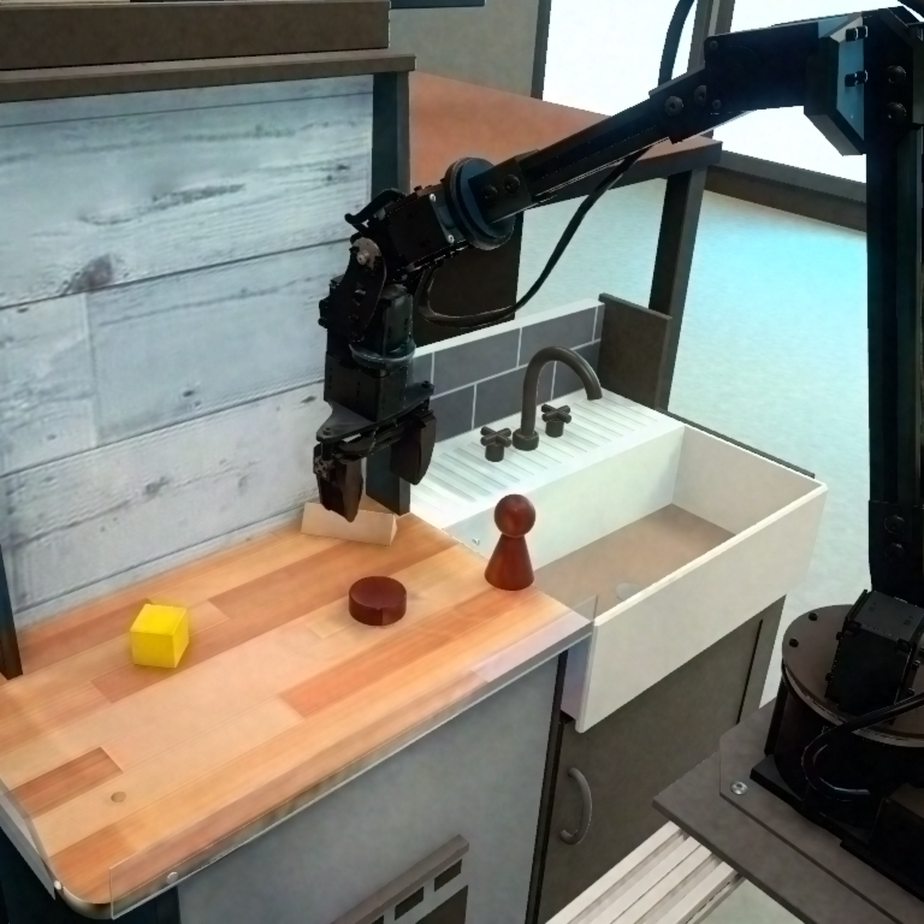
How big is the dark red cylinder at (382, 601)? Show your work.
Real size ≈ 4.1 cm
Endpoints: (348, 601), (406, 601)
Size in pixels = 406 − 348 = 58 px
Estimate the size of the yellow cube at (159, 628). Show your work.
Real size ≈ 4.0 cm
Endpoints: (156, 666), (162, 606)
Size in pixels = √((162 − 156)² + (666 − 606)²) = 60 px
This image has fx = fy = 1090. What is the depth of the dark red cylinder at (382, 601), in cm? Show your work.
Depth = focal length × real size ÷ size in pixels = 1090 × 4.1 ÷ 58 = 77.1 cm
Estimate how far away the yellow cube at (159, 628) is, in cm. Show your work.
Depth = focal length × real size ÷ size in pixels = 1090 × 4.0 ÷ 60 = 72.7 cm
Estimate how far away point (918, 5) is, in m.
0.419
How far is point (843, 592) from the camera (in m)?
1.833
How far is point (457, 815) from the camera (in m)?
0.803
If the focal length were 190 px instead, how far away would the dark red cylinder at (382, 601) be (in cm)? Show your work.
Depth = focal length × real size ÷ size in pixels = 190 × 4.1 ÷ 58 = 13.4 cm
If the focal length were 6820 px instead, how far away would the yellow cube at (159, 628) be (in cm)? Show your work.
Depth = focal length × real size ÷ size in pixels = 6820 × 4.0 ÷ 60 = 454.7 cm
